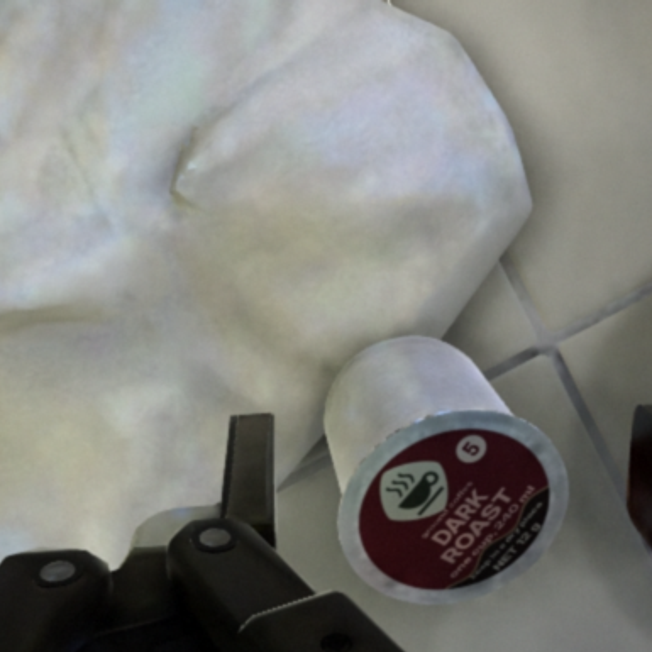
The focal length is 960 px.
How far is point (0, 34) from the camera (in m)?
0.224
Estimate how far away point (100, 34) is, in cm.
22.3
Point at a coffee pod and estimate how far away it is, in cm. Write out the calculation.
Position in the image: (434, 513)
Endpoints: (333, 384), (520, 575)
Apparent span = √((520 - 333)² + (575 - 384)²) = 267 px
Real span ≈ 5.9 cm
Distance = focal length · real span / apparent span = 960 · 5.9 / 267 = 21.2 cm
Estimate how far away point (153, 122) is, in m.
0.224
